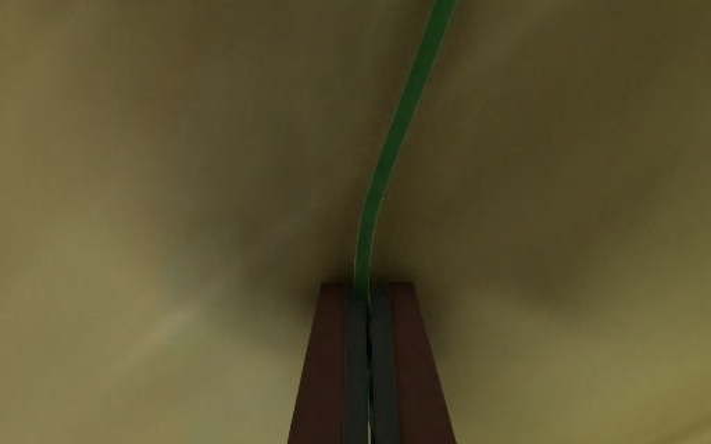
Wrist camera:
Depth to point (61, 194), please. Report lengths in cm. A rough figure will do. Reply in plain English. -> In camera coordinates, point (61, 194) has a depth of 10 cm.
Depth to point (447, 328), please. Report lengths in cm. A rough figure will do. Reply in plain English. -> In camera coordinates, point (447, 328) has a depth of 12 cm.
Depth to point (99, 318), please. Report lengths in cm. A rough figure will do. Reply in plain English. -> In camera coordinates, point (99, 318) has a depth of 12 cm.
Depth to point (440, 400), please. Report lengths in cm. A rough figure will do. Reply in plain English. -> In camera coordinates, point (440, 400) has a depth of 9 cm.
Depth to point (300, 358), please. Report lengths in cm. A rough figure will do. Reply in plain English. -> In camera coordinates, point (300, 358) has a depth of 13 cm.
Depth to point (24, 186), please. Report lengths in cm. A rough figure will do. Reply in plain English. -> In camera coordinates, point (24, 186) has a depth of 10 cm.
